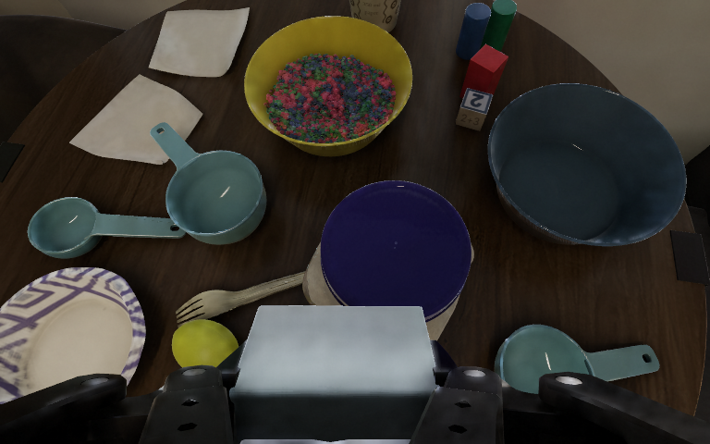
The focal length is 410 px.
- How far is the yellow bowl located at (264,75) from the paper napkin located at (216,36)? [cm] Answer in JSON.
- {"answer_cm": 15.0}
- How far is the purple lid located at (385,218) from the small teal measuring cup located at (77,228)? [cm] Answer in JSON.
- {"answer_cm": 35.7}
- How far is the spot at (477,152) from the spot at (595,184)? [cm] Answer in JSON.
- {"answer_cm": 12.7}
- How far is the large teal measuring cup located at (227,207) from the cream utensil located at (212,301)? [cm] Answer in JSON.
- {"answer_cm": 10.5}
